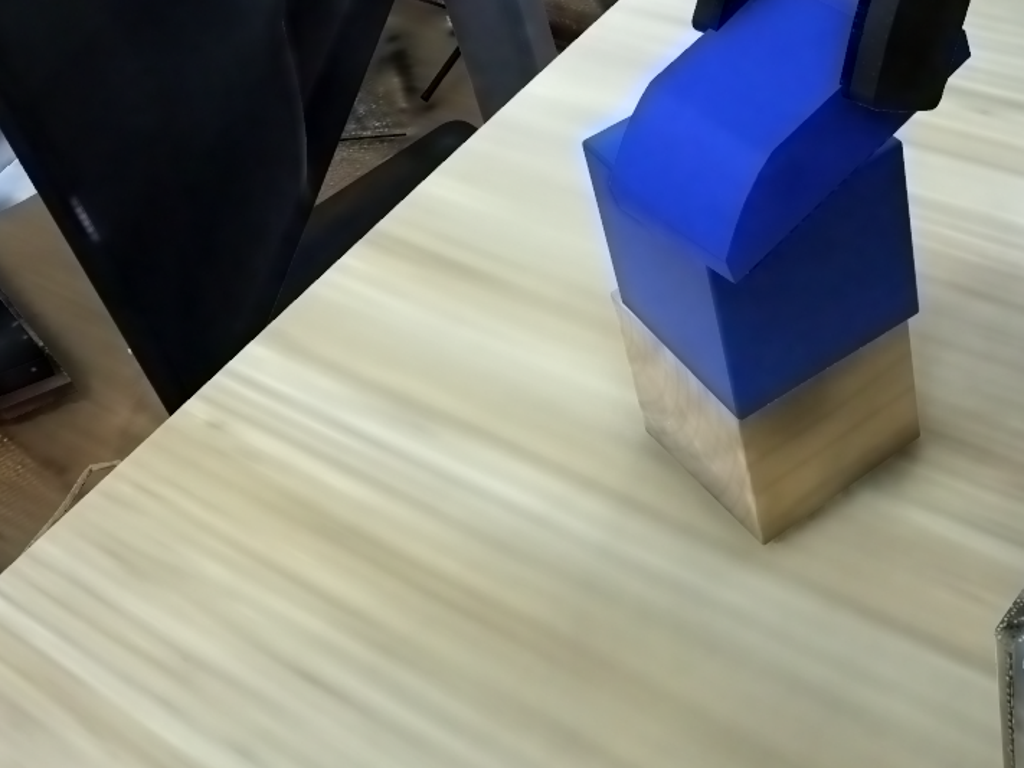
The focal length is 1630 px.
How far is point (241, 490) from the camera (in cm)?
44.3
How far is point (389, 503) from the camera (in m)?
0.43
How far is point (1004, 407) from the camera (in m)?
0.41
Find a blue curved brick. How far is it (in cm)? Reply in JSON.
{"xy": [726, 203], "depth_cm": 28.0}
